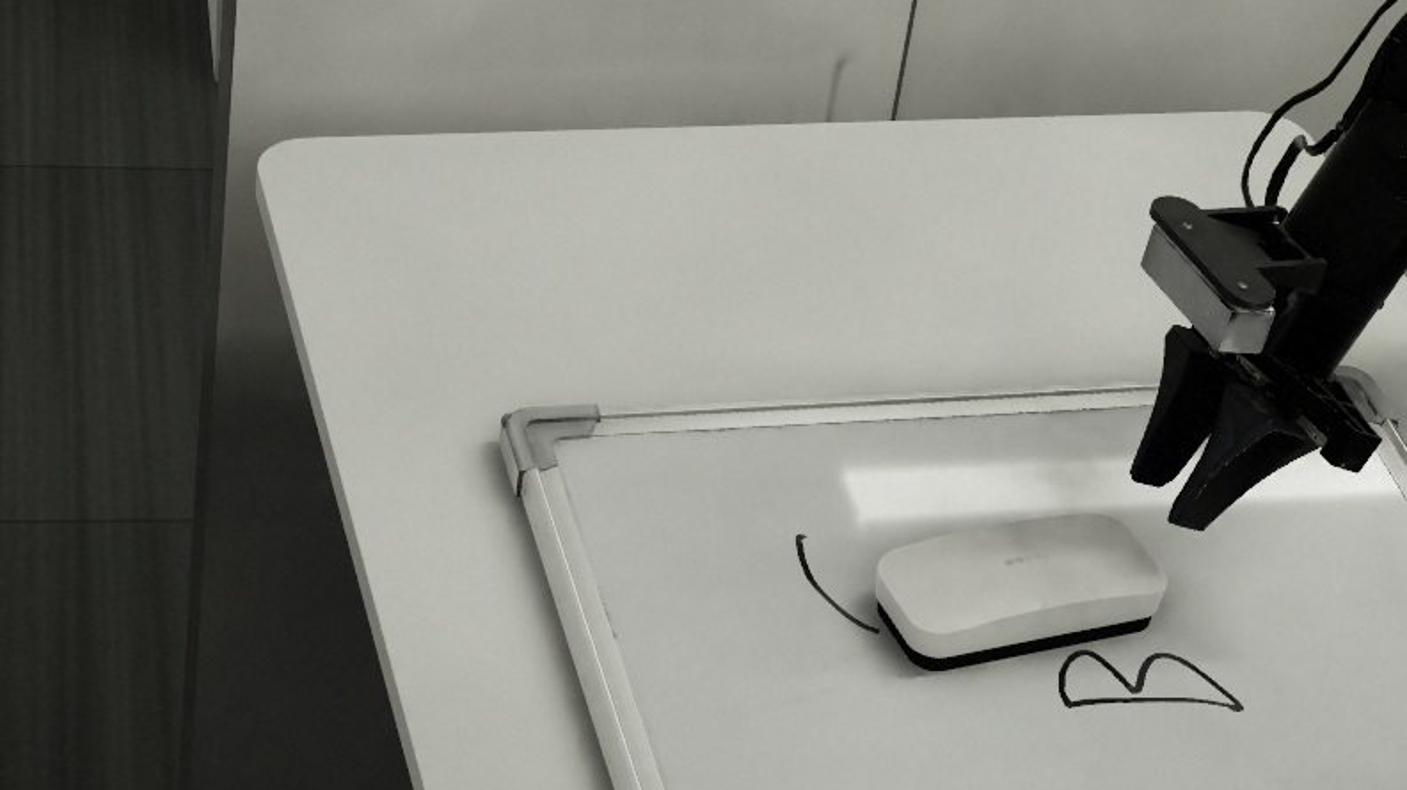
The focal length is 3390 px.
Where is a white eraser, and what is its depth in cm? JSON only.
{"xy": [954, 583], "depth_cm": 149.6}
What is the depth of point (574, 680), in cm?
147.3
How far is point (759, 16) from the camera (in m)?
1.842
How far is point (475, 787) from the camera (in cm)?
141.3
